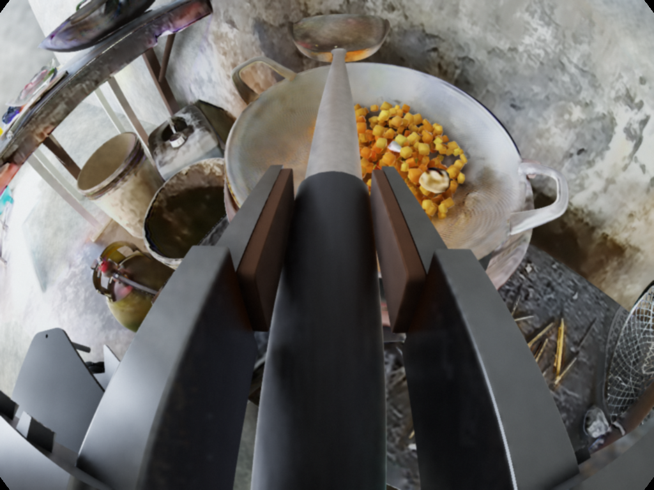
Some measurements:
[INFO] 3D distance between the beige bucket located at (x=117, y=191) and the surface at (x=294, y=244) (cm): 100.0
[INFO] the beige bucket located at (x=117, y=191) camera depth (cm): 74.5
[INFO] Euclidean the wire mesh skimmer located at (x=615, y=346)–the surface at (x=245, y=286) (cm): 48.4
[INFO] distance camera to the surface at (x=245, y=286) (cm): 4.2
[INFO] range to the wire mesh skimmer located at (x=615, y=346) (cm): 22.0
